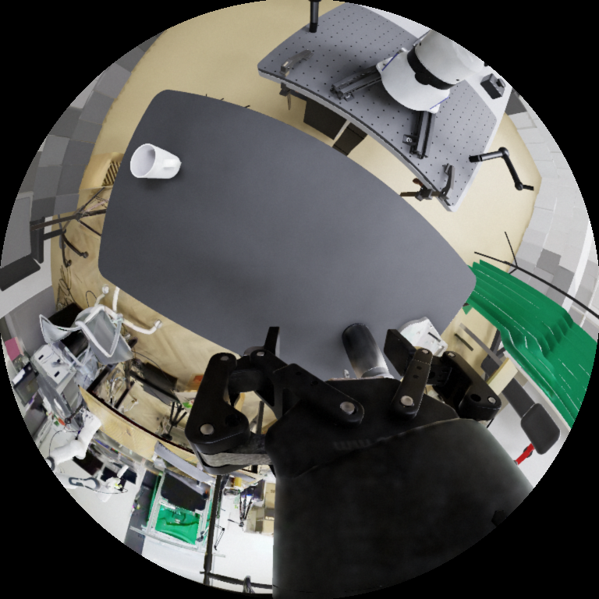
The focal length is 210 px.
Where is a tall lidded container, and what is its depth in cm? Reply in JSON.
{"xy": [368, 352], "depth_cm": 50.3}
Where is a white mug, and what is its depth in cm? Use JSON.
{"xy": [157, 161], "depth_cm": 31.2}
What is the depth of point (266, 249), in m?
0.53
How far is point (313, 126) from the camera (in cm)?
89.2
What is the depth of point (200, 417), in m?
0.06
